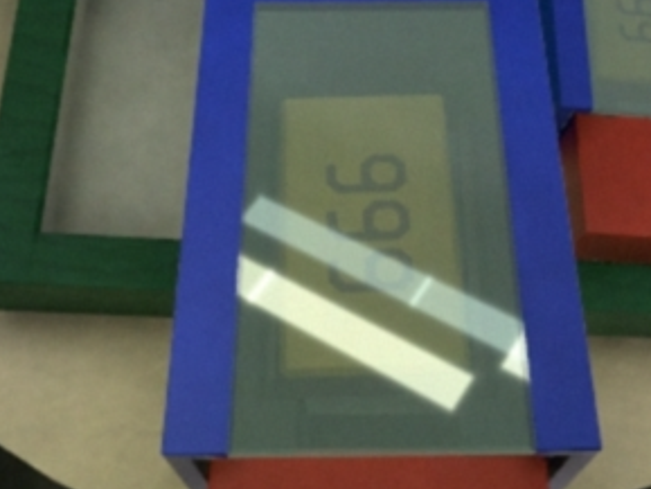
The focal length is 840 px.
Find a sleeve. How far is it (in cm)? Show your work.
Pixel: (411, 289)
Opposite edges: (182, 225), (569, 225)
Size in the image = 569 - 182 = 387 px
True size ≈ 4.6 cm
Distance = focal length × true size / size in the image = 840 × 4.6 / 387 = 10.0 cm
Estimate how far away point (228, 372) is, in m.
0.091
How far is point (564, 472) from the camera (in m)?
0.095
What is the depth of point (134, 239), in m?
0.161
